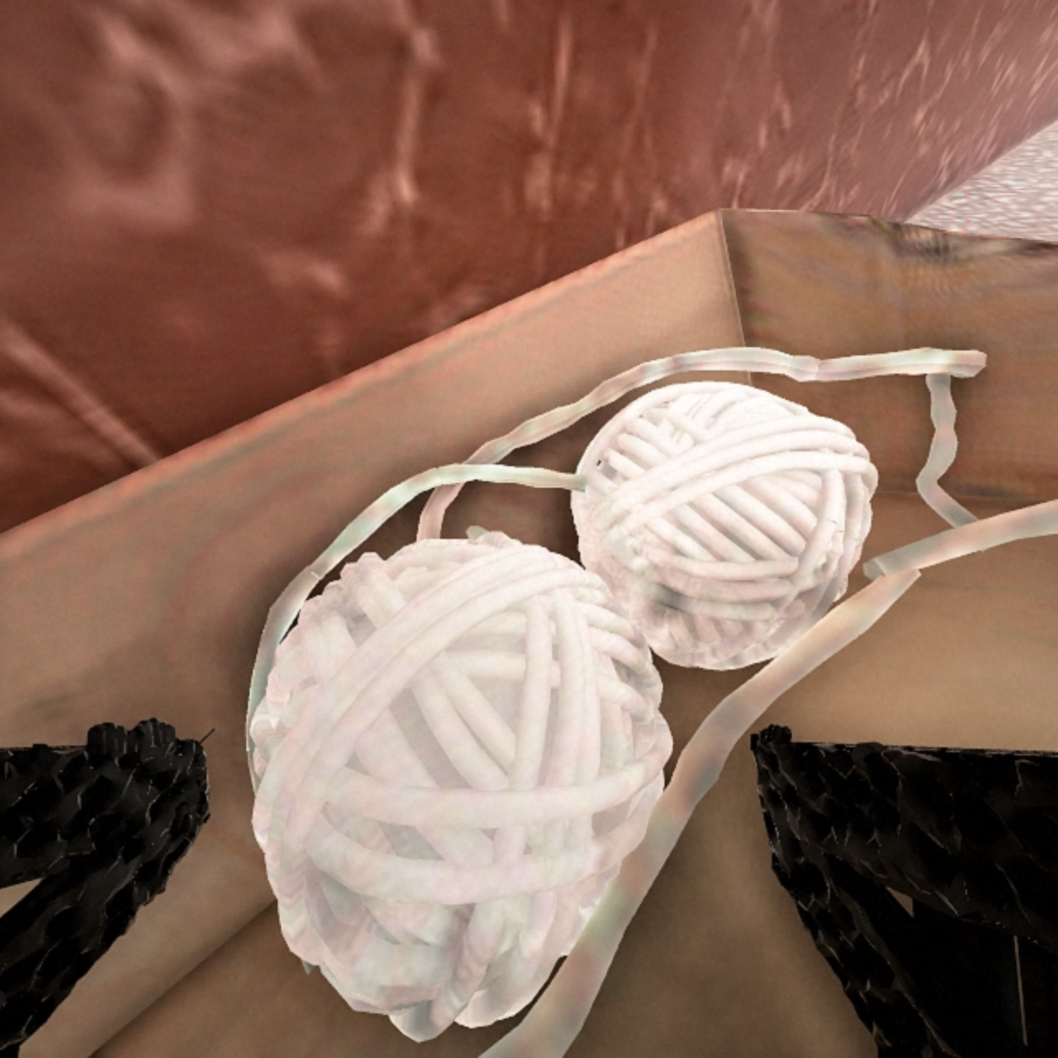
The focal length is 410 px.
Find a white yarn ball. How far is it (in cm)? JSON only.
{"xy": [422, 686], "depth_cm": 5.1}
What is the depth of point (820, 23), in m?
0.16
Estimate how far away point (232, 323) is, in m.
0.10
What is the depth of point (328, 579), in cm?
9.8
